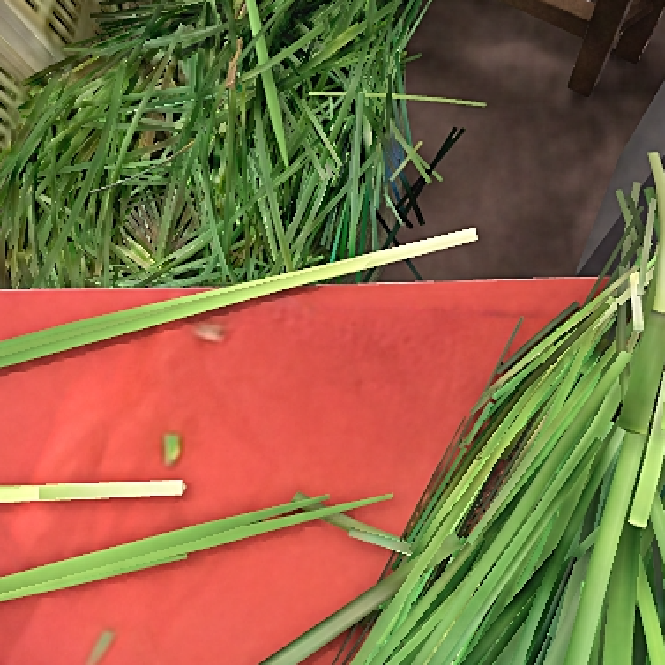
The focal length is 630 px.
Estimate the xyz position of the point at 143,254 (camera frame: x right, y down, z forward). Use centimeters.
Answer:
(-13.0, -5.3, 46.1)

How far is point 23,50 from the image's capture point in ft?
1.667

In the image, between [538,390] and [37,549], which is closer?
[538,390]

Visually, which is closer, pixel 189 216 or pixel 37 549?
pixel 37 549

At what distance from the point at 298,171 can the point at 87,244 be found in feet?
0.557

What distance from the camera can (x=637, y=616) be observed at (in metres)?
0.183

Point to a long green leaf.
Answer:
(141, 314)

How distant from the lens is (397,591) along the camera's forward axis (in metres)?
0.230

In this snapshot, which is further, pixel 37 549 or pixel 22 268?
pixel 22 268

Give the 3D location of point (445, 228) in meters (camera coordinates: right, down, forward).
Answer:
(0.117, -0.105, 0.645)

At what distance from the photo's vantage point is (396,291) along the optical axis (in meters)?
0.261

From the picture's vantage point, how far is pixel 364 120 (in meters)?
0.419

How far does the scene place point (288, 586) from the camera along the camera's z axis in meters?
0.245

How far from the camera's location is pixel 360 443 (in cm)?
25.1

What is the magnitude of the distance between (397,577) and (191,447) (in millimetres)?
99

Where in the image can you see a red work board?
(180,383)

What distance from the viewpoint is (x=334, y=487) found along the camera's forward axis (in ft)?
0.818

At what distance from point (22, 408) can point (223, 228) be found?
0.198 meters

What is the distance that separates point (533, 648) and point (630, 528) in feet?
0.188
